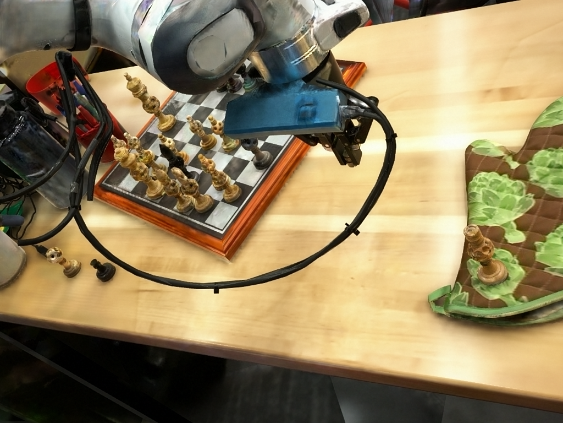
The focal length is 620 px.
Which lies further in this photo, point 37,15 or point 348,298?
point 348,298

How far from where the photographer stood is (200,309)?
836mm

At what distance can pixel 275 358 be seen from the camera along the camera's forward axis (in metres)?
0.75

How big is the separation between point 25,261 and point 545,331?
856 mm

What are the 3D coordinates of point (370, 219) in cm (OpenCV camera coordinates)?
(11.5, 1.0, 79.4)

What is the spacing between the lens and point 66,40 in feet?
1.97

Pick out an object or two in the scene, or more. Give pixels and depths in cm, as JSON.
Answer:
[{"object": "tall gold king", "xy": [143, 95], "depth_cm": 104.3}]

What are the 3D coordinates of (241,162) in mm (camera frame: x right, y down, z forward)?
(-61, -75, 949)

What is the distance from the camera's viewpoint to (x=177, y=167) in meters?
0.94

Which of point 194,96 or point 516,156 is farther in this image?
point 194,96

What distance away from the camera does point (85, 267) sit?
3.292 ft

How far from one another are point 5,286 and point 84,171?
9.55 inches

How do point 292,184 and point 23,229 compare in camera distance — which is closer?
point 292,184

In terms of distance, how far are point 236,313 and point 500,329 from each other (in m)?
0.33

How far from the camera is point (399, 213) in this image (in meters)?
0.78

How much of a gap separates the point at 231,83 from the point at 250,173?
0.715 ft

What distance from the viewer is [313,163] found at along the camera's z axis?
90.5 cm

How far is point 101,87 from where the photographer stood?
135.0 cm
